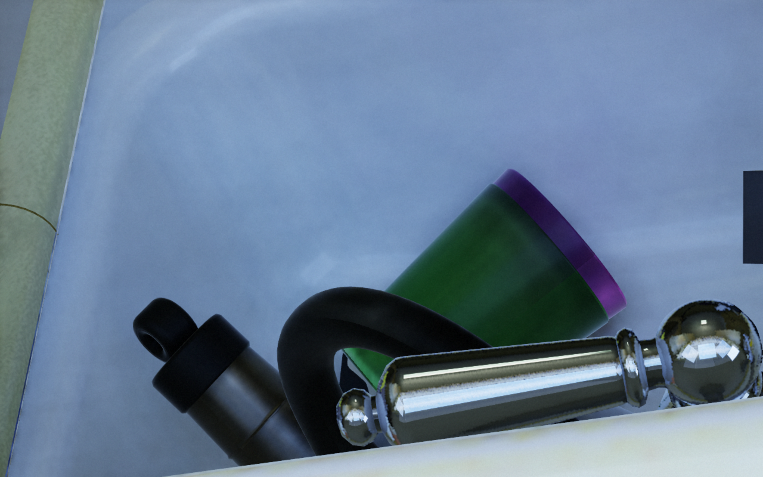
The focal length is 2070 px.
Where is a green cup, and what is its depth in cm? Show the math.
Location: (604, 282)
Edges: (504, 171), (622, 310)
Size in pixels = sqrt((622 - 504)^2 + (310 - 171)^2) = 182 px
True size ≈ 7.3 cm
Depth = focal length * true size / size in pixels = 2070 * 7.3 / 182 = 83.0 cm
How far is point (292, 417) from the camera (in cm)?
70.8
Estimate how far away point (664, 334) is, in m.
0.390
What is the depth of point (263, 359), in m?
0.720
